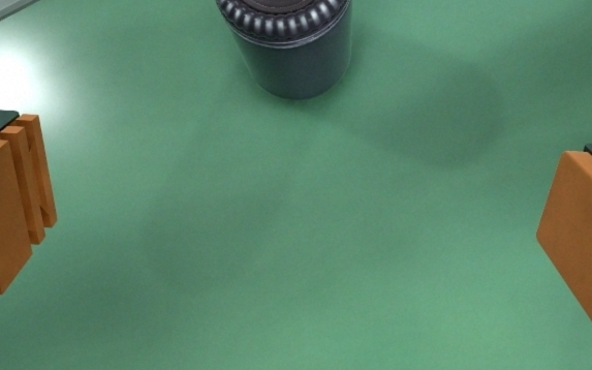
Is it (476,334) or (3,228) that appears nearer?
(3,228)

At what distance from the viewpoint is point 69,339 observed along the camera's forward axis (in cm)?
29.2

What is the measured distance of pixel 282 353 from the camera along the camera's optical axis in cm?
28.0

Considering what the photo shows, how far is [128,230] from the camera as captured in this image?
300 millimetres

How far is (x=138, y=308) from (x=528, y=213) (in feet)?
0.697

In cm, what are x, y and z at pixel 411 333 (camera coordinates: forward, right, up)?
(27.5, 5.9, -7.6)

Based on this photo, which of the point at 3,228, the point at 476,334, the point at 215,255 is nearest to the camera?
the point at 3,228

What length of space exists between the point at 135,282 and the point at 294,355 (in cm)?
9.4

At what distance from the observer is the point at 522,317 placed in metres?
0.272

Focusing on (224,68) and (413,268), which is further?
(224,68)

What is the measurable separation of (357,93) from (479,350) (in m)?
0.149

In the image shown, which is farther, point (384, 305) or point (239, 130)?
point (239, 130)

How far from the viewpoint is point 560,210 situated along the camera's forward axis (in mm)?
71

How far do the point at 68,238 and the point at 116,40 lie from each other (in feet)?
0.393

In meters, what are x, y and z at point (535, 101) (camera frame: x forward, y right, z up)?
(0.291, 0.130, 0.045)

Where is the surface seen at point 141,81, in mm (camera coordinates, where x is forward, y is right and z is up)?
(316, -91, 61)

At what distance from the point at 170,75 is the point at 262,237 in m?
0.110

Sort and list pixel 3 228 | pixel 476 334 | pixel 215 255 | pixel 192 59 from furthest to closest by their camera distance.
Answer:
pixel 192 59
pixel 215 255
pixel 476 334
pixel 3 228

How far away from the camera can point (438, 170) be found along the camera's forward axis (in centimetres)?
29.0

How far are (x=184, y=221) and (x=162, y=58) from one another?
99 mm

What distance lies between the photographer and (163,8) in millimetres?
324

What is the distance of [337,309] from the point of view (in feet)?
0.922

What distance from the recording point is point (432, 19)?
306 mm
